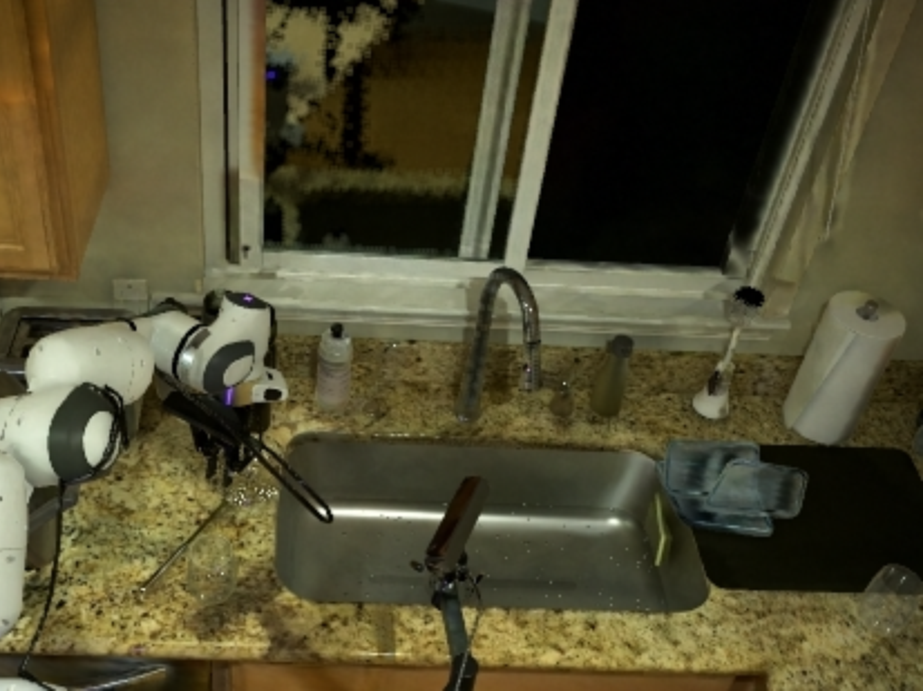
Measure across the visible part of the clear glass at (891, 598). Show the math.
Real size ≈ 12.1 cm
Opposite edges: (870, 630), (910, 570)
Apparent size = sqrt((910 - 870)^2 + (630 - 570)^2) = 72 px
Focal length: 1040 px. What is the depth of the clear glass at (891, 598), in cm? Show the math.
Depth = focal length * real size / apparent size = 1040 * 12.1 / 72 = 174.8 cm
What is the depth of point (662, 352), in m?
2.14
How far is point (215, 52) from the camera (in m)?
1.81
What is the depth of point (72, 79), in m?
1.55
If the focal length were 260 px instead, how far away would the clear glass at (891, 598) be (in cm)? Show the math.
Depth = focal length * real size / apparent size = 260 * 12.1 / 72 = 43.7 cm
